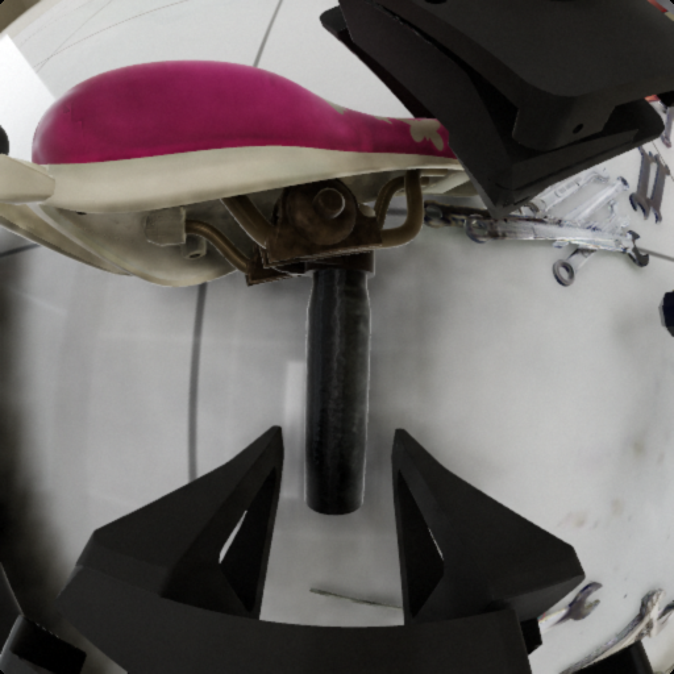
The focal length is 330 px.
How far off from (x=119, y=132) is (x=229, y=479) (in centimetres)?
7.4

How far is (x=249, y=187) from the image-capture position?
0.052 metres

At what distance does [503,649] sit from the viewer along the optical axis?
24 mm

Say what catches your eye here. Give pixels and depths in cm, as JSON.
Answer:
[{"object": "dark open-ended spanner", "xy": [645, 158], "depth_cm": 17.6}]

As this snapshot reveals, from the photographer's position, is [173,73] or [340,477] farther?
[340,477]

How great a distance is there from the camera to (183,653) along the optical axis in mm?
25

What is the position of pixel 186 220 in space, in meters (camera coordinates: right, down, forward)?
(-0.060, -0.046, 0.114)

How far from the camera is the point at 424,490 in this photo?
0.069 metres

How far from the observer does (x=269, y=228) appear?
7.9cm

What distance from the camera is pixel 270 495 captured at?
0.308ft

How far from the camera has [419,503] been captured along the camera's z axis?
0.072 meters

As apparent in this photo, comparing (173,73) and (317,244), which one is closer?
(173,73)

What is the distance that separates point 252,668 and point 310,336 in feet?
0.304

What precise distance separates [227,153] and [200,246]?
0.089 metres

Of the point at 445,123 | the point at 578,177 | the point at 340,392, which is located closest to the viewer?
the point at 445,123

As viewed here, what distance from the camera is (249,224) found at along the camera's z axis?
7.6cm

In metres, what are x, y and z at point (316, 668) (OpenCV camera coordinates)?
(-0.003, 0.041, 0.026)

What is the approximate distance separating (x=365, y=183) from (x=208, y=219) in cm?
7.1
